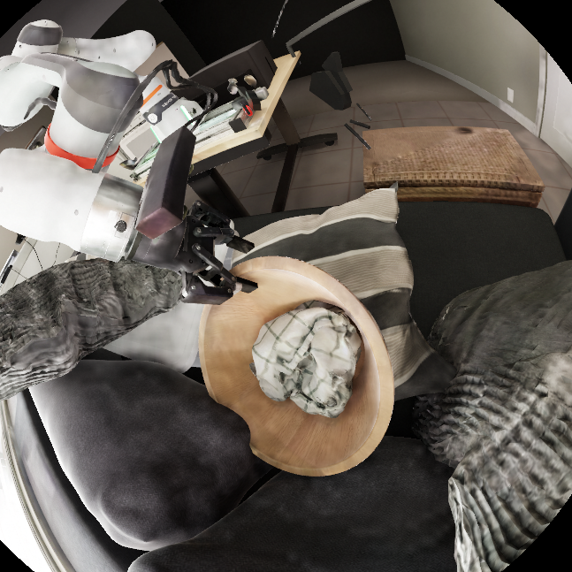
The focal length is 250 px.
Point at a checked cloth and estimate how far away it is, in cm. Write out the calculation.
Location: (296, 355)
Edges: (295, 403), (316, 300)
Apparent span = sqrt((316 - 295)^2 + (403 - 300)^2) = 105 px
Real span ≈ 16.2 cm
Distance from the camera = focal length * real span / apparent span = 250 * 16.2 / 105 = 38.6 cm
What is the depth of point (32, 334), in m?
0.235
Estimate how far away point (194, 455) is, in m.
0.285
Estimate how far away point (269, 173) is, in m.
1.766
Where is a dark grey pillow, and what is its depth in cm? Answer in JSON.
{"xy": [109, 293], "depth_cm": 40.8}
